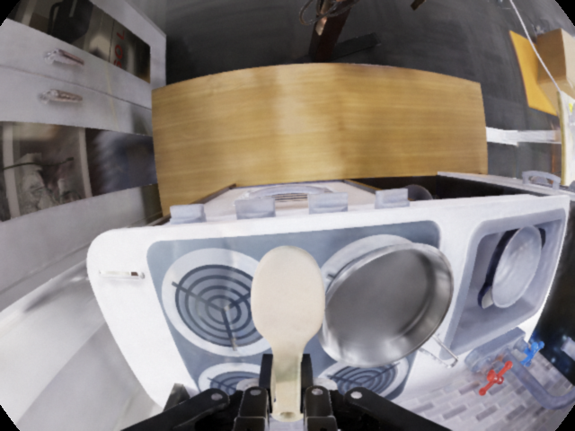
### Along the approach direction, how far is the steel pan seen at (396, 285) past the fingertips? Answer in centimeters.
~4.8 centimeters.

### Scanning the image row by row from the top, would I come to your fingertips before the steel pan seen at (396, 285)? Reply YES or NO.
NO.

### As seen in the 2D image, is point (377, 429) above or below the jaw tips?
Below.

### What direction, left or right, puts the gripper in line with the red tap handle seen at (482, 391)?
Right.

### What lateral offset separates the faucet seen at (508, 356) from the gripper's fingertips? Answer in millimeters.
310 millimeters right.

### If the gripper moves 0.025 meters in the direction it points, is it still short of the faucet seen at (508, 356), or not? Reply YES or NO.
YES.

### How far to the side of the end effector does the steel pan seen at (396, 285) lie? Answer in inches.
3.8 inches right.

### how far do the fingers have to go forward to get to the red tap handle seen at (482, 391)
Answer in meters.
~0.037 meters.

